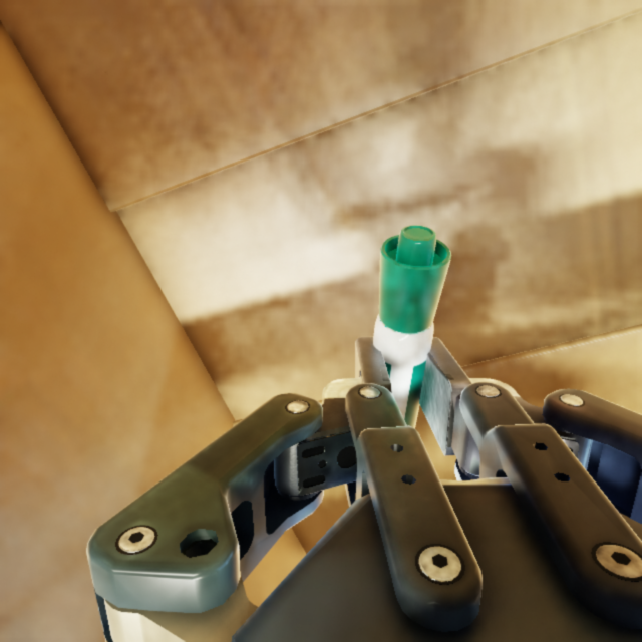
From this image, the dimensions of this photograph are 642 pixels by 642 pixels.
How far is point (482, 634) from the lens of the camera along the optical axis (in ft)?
0.22

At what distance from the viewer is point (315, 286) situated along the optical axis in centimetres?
20.9

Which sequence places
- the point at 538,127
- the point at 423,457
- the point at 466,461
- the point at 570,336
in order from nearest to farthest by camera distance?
the point at 423,457, the point at 466,461, the point at 538,127, the point at 570,336

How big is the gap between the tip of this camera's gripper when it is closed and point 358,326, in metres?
0.05

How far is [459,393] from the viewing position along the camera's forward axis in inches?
5.29

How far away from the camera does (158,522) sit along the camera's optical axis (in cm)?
8.2

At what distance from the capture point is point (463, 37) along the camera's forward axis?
0.16m

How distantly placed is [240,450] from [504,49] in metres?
0.14

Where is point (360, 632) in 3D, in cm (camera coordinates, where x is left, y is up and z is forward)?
(-0.5, -4.1, 6.7)

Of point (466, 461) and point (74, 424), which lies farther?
point (74, 424)

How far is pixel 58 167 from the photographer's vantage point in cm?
17.4

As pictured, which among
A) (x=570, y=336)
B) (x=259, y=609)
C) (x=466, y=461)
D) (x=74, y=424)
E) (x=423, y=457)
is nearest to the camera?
(x=259, y=609)

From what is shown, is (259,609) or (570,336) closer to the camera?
(259,609)

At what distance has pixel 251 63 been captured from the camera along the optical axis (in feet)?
0.54

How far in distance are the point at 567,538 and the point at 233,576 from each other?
1.99 inches

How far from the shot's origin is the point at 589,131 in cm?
17.1

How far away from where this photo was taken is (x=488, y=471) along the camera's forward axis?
0.11m

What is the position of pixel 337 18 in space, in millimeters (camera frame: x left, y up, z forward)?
(-5, 94, 157)

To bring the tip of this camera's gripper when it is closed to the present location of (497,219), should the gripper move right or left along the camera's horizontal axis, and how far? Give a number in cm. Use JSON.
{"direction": "right", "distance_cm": 4.1}

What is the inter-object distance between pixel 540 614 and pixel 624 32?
168 millimetres

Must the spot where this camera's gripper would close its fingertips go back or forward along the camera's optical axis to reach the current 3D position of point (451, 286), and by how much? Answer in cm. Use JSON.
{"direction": "forward", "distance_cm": 3.4}

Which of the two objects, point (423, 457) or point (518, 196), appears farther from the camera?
point (518, 196)

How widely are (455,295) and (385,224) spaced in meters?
0.04

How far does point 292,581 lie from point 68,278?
12.9 centimetres

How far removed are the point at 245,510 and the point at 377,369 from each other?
0.06 meters

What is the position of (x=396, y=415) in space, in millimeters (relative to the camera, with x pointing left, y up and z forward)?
(-17, -21, 114)

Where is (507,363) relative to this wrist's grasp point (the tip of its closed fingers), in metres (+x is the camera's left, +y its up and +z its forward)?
(-0.054, -0.004, 0.045)
